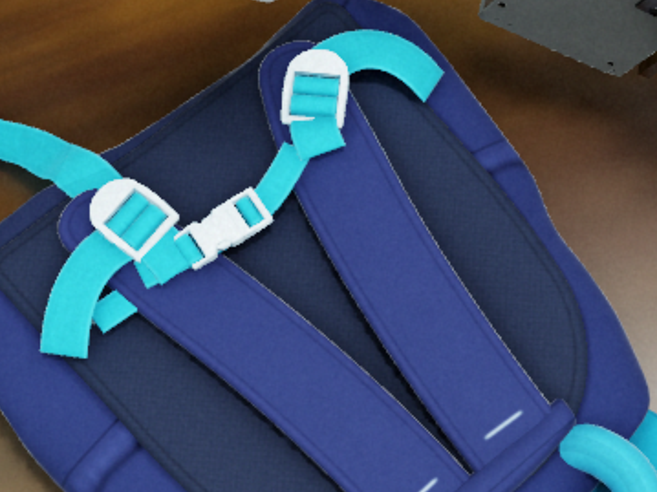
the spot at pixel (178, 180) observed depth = 85.2 centimeters
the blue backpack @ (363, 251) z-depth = 81.7 centimeters
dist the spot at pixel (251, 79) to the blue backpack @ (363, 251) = 11.6 centimeters
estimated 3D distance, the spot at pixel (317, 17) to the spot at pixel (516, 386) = 22.5 centimeters
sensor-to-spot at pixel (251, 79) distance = 86.7 centimeters
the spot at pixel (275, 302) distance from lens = 81.6 centimeters
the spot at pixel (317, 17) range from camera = 87.4 centimeters
